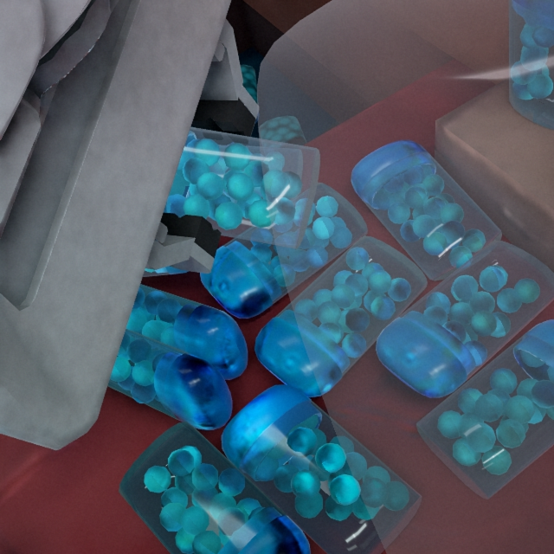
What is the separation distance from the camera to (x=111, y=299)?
20.6 cm

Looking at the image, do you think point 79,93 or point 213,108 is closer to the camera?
point 79,93

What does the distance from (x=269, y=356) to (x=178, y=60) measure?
12.2 centimetres

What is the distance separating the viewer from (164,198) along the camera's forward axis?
0.732 feet

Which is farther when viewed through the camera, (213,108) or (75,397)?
(213,108)

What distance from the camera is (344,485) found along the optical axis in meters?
0.25

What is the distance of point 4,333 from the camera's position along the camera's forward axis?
173 millimetres

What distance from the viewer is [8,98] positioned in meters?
0.15

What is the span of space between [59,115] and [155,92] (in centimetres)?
3.5

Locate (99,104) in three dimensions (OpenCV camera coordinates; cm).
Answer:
(-4.5, -4.3, 19.6)

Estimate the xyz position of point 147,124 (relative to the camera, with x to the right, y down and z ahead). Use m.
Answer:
(-0.035, -0.041, 0.211)

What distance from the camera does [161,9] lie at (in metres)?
0.21

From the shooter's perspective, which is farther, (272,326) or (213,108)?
(272,326)

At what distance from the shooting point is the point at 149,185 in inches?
8.45

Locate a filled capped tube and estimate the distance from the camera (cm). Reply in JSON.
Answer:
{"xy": [171, 497], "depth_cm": 26.7}

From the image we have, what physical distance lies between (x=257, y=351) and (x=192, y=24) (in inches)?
5.09

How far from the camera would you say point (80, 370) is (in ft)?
0.65

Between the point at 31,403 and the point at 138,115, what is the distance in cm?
8.0
